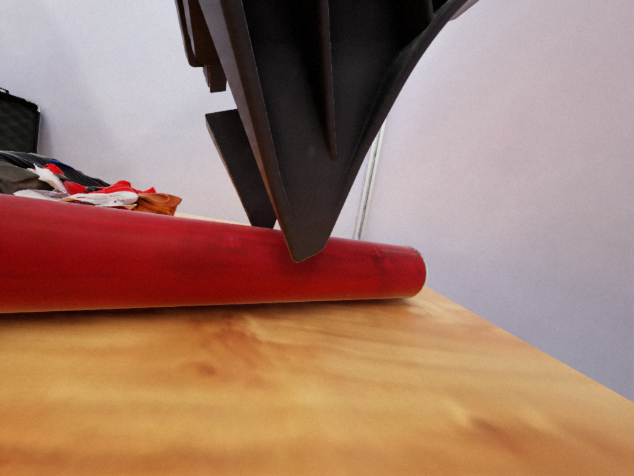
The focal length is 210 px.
Calculate the distance from point column 589, row 409 to the red cylinder at column 119, row 261. 6.7in
Calculate the distance from point column 308, row 30 to point column 126, row 111. 32.9in
Calculate the distance from point column 166, row 402 to point column 329, row 365. 1.8in
Calculate the distance from point column 608, row 0 to point column 556, row 326. 10.1in
How much distance separates the camera from the red cylinder at column 119, row 261? 2.7in
